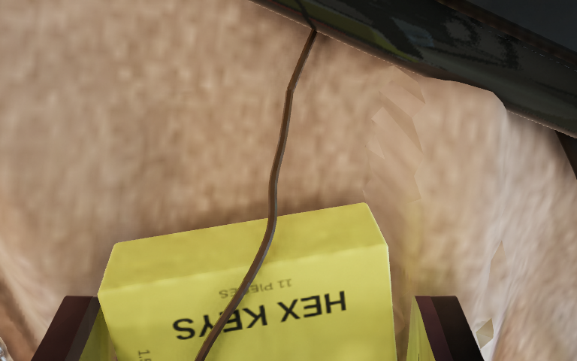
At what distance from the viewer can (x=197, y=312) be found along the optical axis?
0.101 metres

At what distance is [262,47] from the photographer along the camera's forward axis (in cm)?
12.7

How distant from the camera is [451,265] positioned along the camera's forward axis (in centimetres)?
12.4

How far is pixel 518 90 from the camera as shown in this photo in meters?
0.119

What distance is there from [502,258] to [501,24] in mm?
50

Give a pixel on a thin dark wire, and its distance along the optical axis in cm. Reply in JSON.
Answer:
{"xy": [262, 256], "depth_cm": 9.8}

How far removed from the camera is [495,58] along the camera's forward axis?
114 mm

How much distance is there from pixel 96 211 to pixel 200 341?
0.037 m

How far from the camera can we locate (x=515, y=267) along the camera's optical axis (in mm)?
140

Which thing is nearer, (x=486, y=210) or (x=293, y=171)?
(x=486, y=210)

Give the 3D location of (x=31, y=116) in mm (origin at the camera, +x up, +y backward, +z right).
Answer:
(12, -117, -47)

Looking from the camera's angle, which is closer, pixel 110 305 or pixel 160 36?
pixel 110 305

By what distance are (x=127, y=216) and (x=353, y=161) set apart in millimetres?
49

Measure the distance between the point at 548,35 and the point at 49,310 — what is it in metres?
0.107

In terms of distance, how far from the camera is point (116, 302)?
9.9cm

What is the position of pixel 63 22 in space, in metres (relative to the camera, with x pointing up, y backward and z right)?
(0.029, -0.119, -0.042)

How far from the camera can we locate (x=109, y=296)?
0.323 ft

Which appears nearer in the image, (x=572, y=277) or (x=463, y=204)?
(x=463, y=204)
